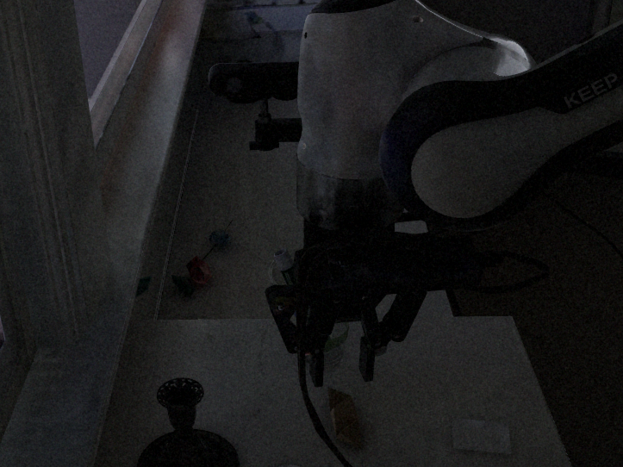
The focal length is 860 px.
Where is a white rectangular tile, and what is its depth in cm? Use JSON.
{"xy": [481, 441], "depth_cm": 78.8}
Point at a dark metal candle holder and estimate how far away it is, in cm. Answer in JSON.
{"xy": [177, 400], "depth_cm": 76.3}
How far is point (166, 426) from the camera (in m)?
0.84
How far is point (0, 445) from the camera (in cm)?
73.0
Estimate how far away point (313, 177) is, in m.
0.66
